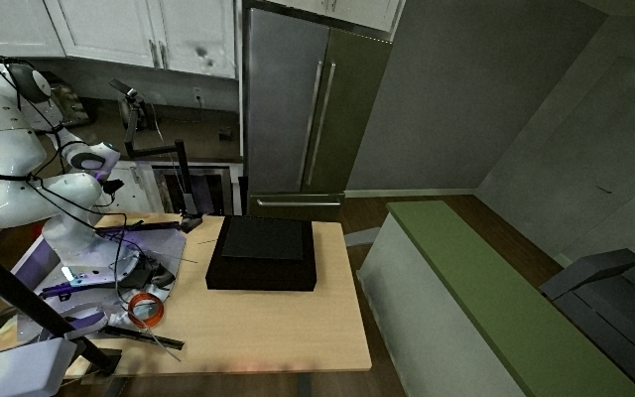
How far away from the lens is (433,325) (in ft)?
4.24

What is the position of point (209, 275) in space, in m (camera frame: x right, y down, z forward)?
(-0.420, 0.300, 0.893)

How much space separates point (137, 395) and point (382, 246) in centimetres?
173.0

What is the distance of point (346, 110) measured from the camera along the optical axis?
61.74 inches

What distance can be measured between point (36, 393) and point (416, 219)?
163.2cm

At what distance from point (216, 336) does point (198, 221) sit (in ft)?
1.87

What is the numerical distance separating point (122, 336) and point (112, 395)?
0.86m

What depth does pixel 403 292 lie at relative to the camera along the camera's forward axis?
153.4 centimetres

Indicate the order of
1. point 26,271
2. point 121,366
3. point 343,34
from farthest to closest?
point 343,34 → point 26,271 → point 121,366

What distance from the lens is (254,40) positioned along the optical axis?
1.18 m

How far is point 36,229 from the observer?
108.2 centimetres

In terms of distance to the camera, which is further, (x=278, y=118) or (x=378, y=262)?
(x=378, y=262)

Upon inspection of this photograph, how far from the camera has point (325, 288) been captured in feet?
3.43

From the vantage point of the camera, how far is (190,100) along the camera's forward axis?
6.231 feet

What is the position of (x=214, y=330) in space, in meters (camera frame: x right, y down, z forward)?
(-0.373, 0.478, 0.833)

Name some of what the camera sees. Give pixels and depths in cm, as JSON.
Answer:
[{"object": "headset", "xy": [33, 369], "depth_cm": 44.2}, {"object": "black rectangular slab", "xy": [258, 235], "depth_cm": 106.5}]

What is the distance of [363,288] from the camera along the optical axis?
1.99 metres

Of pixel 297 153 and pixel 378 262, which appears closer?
pixel 297 153
